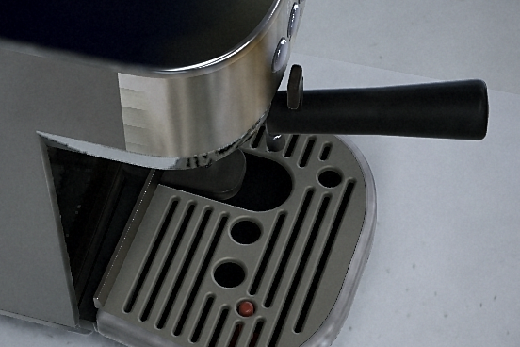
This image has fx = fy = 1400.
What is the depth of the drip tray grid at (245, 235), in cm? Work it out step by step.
True size ≈ 13.0 cm
Edges: (153, 194), (343, 279)
Size in pixels = √((343 − 153)² + (279 − 194)²) = 208 px
Depth = focal length × true size ÷ size in pixels = 1400 × 13.0 ÷ 208 = 87.5 cm
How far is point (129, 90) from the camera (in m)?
0.627
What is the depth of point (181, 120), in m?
0.640
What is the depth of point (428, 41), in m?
0.985
